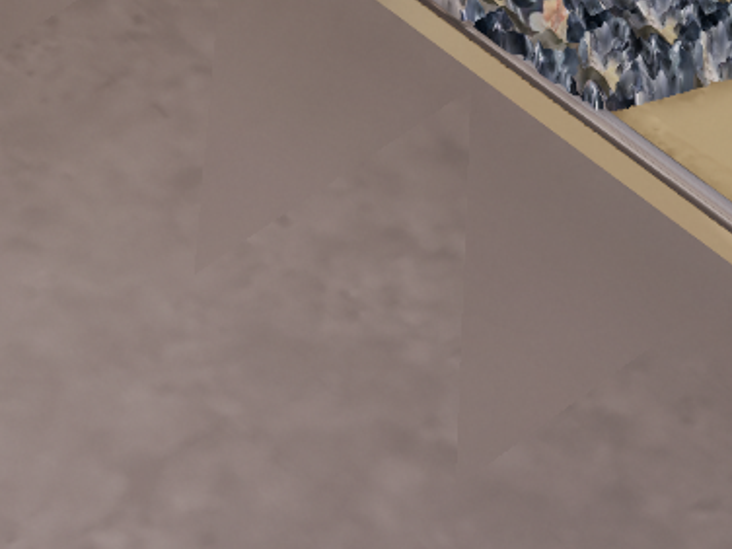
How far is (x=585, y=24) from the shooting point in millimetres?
3536

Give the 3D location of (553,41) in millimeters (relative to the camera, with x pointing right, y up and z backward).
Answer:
(138, 172, -3523)

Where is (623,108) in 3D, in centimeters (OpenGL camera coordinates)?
(18.9, 12.2, -350.3)

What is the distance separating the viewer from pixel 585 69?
138.03 inches

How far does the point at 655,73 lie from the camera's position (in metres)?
3.512

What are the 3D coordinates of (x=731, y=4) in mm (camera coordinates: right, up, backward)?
(270, 199, -3529)

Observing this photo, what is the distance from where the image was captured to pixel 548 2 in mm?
3553

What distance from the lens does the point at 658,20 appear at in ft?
11.617

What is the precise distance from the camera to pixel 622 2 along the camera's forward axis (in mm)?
3555

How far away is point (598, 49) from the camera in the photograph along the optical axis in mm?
3527

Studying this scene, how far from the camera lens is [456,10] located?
3.559 meters

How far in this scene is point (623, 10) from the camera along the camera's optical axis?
3.547m
